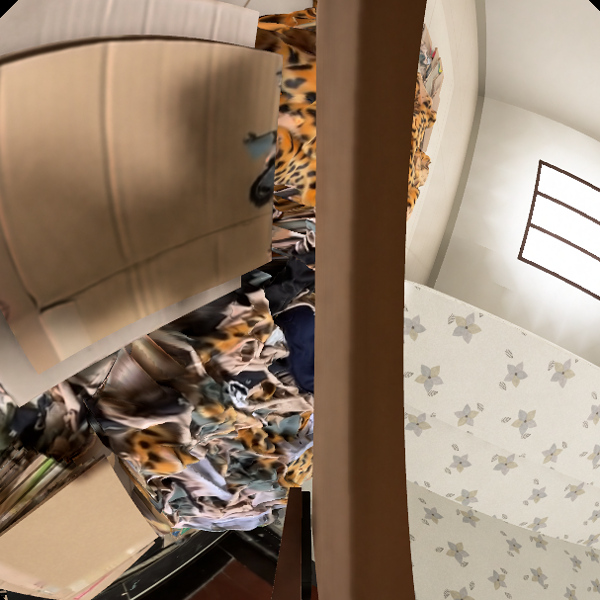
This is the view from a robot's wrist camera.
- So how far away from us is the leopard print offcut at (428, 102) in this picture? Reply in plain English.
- The distance from the camera to the leopard print offcut at (428, 102) is 44.0 centimeters.
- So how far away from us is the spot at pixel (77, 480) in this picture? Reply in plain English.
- The distance from the camera to the spot at pixel (77, 480) is 17.2 centimeters.
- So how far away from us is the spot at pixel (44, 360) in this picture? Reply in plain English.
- The distance from the camera to the spot at pixel (44, 360) is 13.4 centimeters.
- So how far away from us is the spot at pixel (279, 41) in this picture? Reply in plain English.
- The distance from the camera to the spot at pixel (279, 41) is 19.7 centimeters.
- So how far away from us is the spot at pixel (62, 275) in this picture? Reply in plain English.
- The distance from the camera to the spot at pixel (62, 275) is 12.8 centimeters.
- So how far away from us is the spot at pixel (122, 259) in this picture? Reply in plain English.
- The distance from the camera to the spot at pixel (122, 259) is 15.8 centimeters.
